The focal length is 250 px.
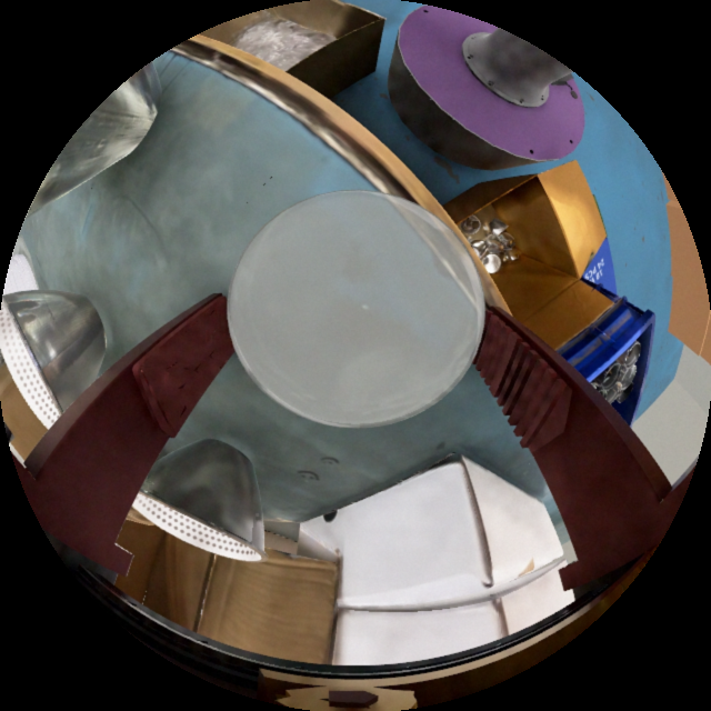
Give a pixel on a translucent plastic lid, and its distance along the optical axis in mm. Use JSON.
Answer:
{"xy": [343, 292], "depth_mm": 68}

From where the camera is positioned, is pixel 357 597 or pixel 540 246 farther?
pixel 540 246

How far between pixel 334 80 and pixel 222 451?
0.904m

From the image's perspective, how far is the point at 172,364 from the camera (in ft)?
0.155

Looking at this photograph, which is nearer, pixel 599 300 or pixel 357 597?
pixel 357 597

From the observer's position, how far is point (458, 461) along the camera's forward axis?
0.108 metres

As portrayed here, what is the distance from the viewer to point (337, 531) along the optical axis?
13.5 cm

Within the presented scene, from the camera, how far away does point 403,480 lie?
4.98 inches

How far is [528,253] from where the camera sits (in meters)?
0.681

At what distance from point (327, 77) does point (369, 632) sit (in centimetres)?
96.1

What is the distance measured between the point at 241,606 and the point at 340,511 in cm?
11.1

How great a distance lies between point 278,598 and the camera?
0.097 meters

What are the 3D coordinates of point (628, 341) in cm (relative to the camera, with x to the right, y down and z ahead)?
(55.8, -2.8, 28.0)

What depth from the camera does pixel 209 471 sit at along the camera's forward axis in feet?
0.262

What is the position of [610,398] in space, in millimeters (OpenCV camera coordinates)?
(632, 106, 370)

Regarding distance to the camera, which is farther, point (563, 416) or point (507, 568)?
point (507, 568)

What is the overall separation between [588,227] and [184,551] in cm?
102.8

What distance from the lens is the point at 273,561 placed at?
0.392 ft
